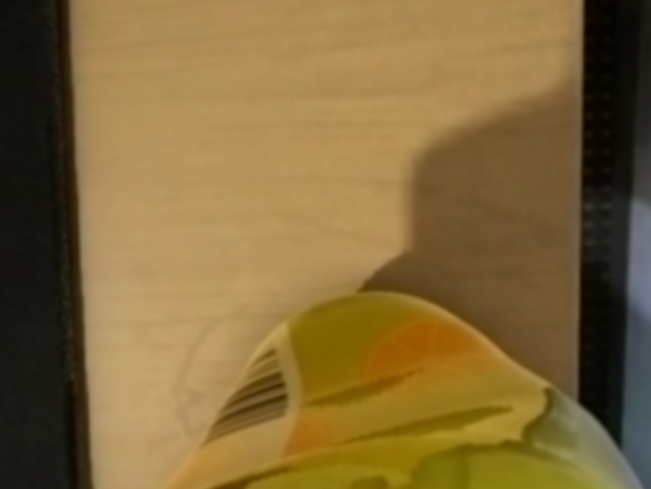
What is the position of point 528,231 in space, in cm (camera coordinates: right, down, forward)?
(5.6, -0.3, 18.0)

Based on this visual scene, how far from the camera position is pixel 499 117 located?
0.178 metres

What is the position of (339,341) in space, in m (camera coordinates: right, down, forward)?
(0.003, 0.020, 0.133)

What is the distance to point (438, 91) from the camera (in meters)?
0.179

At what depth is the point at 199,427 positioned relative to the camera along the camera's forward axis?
186 mm

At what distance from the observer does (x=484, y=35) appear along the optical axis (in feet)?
0.583

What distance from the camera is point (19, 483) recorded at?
0.185 m

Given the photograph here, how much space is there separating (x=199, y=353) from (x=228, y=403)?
0.194ft

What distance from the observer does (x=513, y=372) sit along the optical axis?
98 mm

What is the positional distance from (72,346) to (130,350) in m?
0.015

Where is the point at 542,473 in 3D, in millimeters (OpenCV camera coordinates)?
(19, 20, 54)

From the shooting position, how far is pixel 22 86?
0.179m

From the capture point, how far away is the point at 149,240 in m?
0.183

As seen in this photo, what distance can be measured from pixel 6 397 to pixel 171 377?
0.150 ft

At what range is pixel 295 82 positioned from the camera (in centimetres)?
18.0

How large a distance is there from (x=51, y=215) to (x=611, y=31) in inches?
36.75
